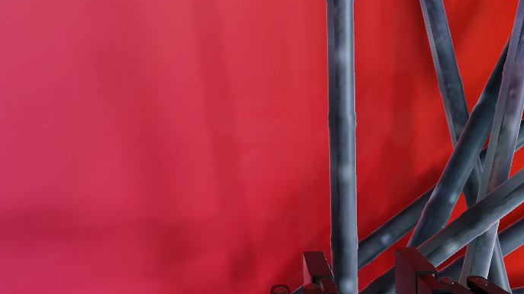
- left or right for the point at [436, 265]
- Right.
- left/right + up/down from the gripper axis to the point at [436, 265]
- 0.043 m to the right, then 0.012 m down.
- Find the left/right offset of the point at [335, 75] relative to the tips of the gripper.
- 0.005 m to the left.
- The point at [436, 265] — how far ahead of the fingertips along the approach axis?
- Roughly 0.037 m.
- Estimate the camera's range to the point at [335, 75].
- Roughly 0.207 m.
